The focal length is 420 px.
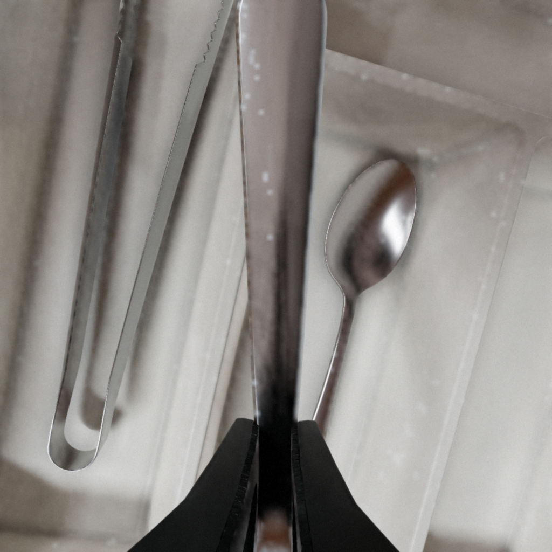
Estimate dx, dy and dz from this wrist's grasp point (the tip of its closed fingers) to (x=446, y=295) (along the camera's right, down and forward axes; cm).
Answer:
(7.5, -3.0, 8.8)

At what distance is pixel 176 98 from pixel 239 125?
36 millimetres

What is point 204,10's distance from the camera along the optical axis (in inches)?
7.30

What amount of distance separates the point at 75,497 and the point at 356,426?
0.472ft

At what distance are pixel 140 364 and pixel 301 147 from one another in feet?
0.49

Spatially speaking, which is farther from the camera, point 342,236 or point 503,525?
point 503,525

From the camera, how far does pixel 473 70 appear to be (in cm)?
20.5

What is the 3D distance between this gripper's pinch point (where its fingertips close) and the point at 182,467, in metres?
0.08

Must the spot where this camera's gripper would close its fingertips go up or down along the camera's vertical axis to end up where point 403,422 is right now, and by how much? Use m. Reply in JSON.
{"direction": "down", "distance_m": 0.030}

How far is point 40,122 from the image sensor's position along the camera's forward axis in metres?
0.17

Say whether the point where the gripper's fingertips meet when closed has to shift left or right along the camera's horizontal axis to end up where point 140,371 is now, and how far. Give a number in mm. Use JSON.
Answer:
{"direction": "left", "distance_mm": 65}

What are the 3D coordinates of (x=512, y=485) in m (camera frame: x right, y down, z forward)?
(0.134, 0.118, 0.237)

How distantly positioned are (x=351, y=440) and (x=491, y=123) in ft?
0.54

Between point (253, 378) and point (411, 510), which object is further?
point (411, 510)

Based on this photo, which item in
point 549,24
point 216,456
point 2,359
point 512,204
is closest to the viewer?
point 216,456

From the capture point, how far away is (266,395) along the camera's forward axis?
8.8cm

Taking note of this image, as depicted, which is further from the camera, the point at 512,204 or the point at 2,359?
the point at 2,359

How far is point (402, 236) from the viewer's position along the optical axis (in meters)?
0.20

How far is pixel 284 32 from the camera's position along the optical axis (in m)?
0.09

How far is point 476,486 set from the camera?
9.22 inches

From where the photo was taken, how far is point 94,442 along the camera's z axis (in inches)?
7.99

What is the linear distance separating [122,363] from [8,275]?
6.0 cm

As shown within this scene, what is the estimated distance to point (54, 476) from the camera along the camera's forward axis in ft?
0.66

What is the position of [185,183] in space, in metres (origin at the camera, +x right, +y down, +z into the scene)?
(-0.042, -0.043, 0.194)

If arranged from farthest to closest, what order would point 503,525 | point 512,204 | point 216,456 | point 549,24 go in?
point 503,525, point 549,24, point 512,204, point 216,456

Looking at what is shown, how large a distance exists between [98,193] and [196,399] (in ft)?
0.32

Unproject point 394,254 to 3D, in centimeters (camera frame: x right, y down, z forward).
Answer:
(5.7, -1.0, 20.2)
